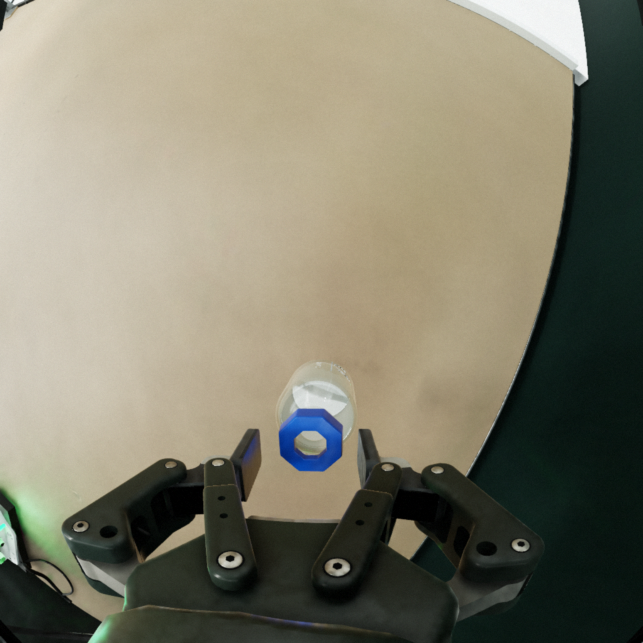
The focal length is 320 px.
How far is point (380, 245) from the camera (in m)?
0.256
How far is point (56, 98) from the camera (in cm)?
24.4
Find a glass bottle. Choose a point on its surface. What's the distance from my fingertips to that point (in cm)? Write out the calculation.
Where the fingertips would meet: at (308, 444), depth ≈ 16.0 cm
Glass bottle: at (329, 407), depth ≈ 18.8 cm
Forward = object depth - fingertip depth = 18.8 - 16.0 = 2.8 cm
Right of the fingertips ≈ 1.1 cm
Down from the fingertips ≈ -1.3 cm
Straight-line distance = √(forward² + right² + down²) = √(2.8² + 1.1² + (-1.3)²) = 3.3 cm
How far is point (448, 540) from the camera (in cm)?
8.5
